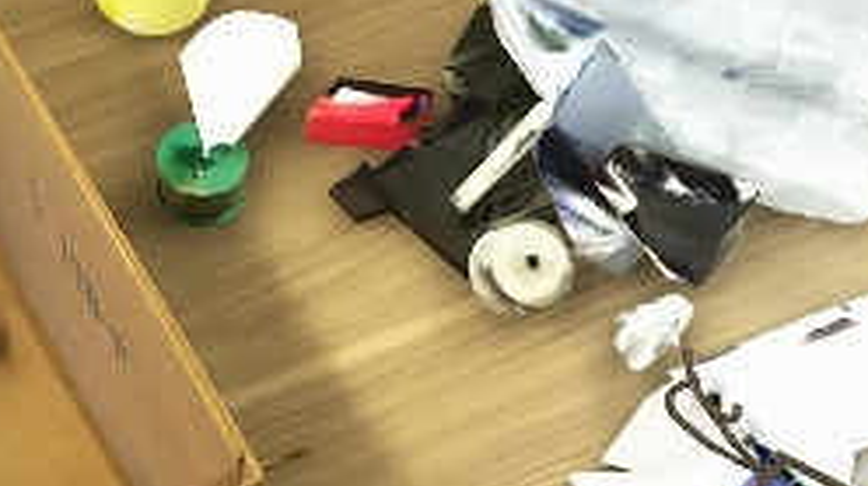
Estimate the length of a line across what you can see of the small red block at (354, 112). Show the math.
Real size ≈ 7.4 cm
Endpoints: (312, 107), (426, 123)
Size in pixels = √((426 - 312)² + (123 - 107)²) = 115 px
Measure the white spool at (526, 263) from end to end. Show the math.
Real size ≈ 6.1 cm
Endpoints: (472, 287), (566, 247)
Size in pixels = √((566 - 472)² + (287 - 247)²) = 102 px
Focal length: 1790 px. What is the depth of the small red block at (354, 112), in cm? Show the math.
Distance from the camera = focal length · real size / size in pixels = 1790 · 7.4 / 115 = 115.2 cm
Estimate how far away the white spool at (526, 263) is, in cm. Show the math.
Distance from the camera = focal length · real size / size in pixels = 1790 · 6.1 / 102 = 107.0 cm
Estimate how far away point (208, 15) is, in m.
1.189
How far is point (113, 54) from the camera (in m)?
1.167
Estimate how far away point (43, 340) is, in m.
1.056
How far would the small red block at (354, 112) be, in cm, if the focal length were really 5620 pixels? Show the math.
Distance from the camera = focal length · real size / size in pixels = 5620 · 7.4 / 115 = 361.6 cm
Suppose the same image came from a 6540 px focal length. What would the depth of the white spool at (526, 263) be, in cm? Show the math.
Distance from the camera = focal length · real size / size in pixels = 6540 · 6.1 / 102 = 391.1 cm
